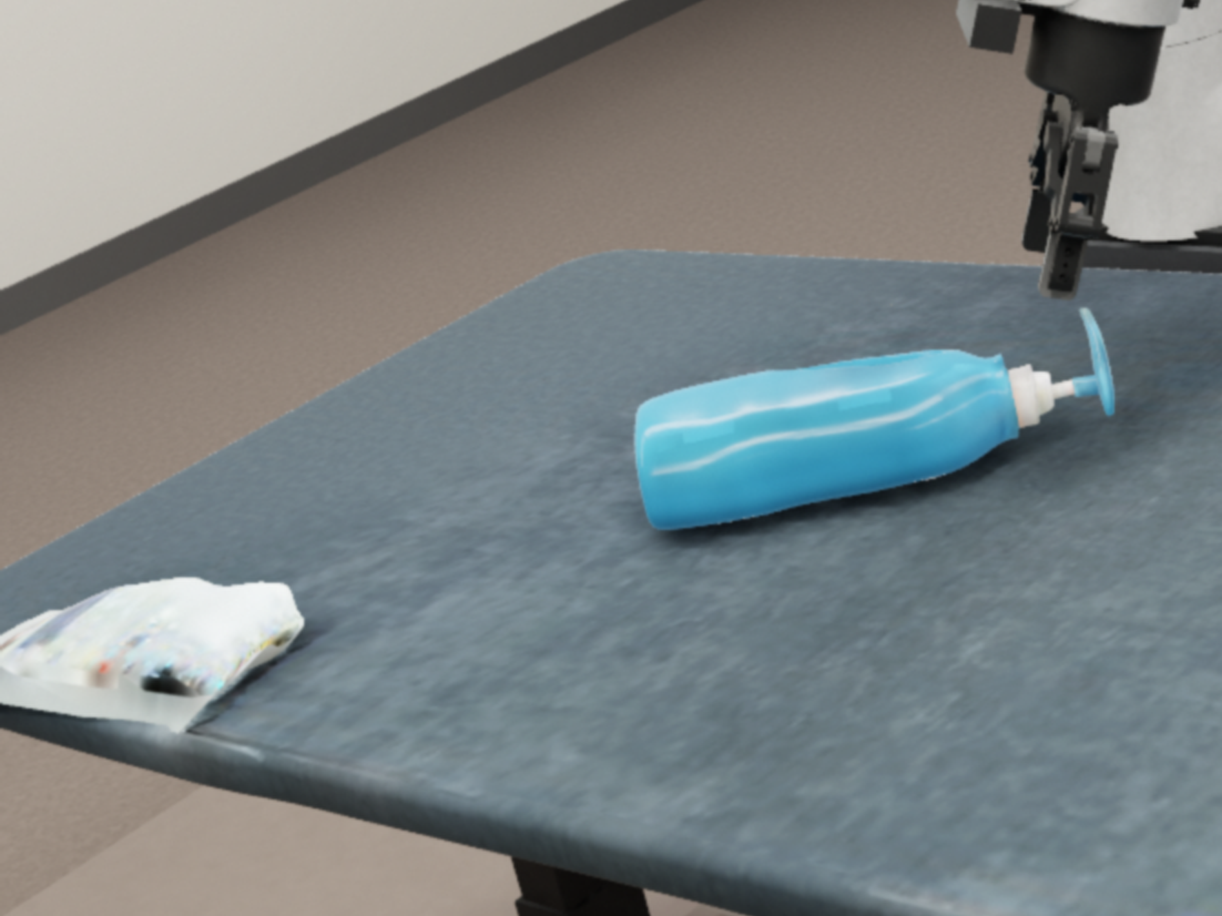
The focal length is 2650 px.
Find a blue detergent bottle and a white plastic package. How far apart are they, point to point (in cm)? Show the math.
Blue detergent bottle: pixel (723, 443), depth ~ 160.3 cm
White plastic package: pixel (132, 627), depth ~ 161.0 cm
Gap across the image ~ 37.7 cm
Depth gap = 161.0 - 160.3 = 0.7 cm
Straight-line distance = sqrt(gap across the image**2 + depth gap**2) = sqrt(37.7**2 + 0.7**2) = 37.7 cm
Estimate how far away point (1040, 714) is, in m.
1.33
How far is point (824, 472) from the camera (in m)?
1.60
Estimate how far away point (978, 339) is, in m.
1.84
